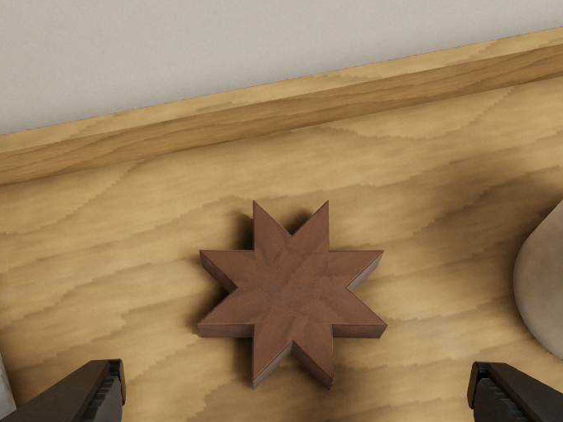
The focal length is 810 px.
Relative to the hand, does point (x=110, y=179) fall on the left or right?
Left

After a 0.7 inches push forward along its pointing axis, is the end effector still shy of point (x=110, y=179)?
Yes

how far sideways is point (x=92, y=215) from the tool tip
Left: 1.1 inches

how far ahead of the gripper tips is the star at (x=289, y=314) along its axis
0.7 inches

what's the forward distance to point (x=92, y=215) from the fingertips along the gripper's axis
1.5 inches

